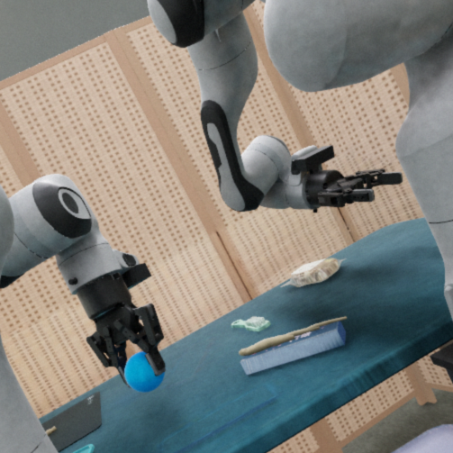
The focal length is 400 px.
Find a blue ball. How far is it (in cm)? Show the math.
Pixel: (144, 377)
Opposite edges: (128, 359), (155, 388)
Size in the image = √((155 − 128)² + (388 − 359)²) = 40 px
Real size ≈ 6.0 cm
Depth = focal length × real size ÷ size in the image = 400 × 6.0 ÷ 40 = 60.0 cm
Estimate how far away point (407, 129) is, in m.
0.351
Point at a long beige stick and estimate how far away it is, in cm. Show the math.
Pixel: (263, 347)
Opposite edges: (238, 353), (345, 316)
Size in the image = √((345 − 238)² + (353 − 316)²) = 113 px
Real size ≈ 17.6 cm
Depth = focal length × real size ÷ size in the image = 400 × 17.6 ÷ 113 = 62.3 cm
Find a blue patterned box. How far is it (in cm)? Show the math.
Pixel: (337, 330)
Opposite edges: (240, 364), (345, 332)
Size in the image = √((345 − 240)² + (364 − 332)²) = 110 px
Real size ≈ 16.6 cm
Depth = focal length × real size ÷ size in the image = 400 × 16.6 ÷ 110 = 60.4 cm
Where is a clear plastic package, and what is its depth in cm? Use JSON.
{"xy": [305, 273], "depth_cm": 100.7}
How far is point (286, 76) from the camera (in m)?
0.335
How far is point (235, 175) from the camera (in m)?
0.815
